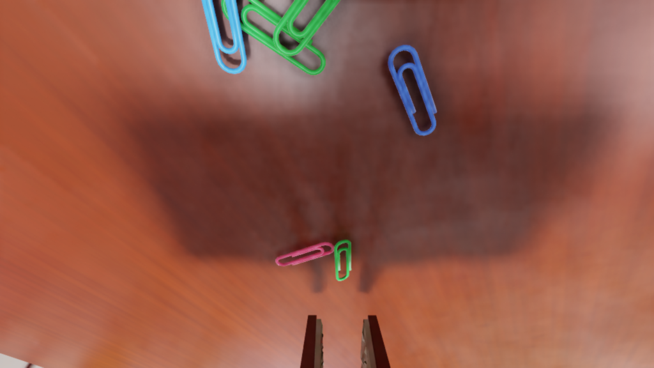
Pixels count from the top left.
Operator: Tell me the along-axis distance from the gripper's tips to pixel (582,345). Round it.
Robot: 5 cm
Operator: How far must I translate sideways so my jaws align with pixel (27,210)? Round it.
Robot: 12 cm left
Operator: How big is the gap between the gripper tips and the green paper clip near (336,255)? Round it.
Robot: 4 cm
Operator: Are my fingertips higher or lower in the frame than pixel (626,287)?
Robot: lower
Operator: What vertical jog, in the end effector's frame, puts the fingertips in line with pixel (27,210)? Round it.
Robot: 6 cm up
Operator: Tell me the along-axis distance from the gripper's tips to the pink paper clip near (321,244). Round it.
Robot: 1 cm
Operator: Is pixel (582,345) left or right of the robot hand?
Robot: right
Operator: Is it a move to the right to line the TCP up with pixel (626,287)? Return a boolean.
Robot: true
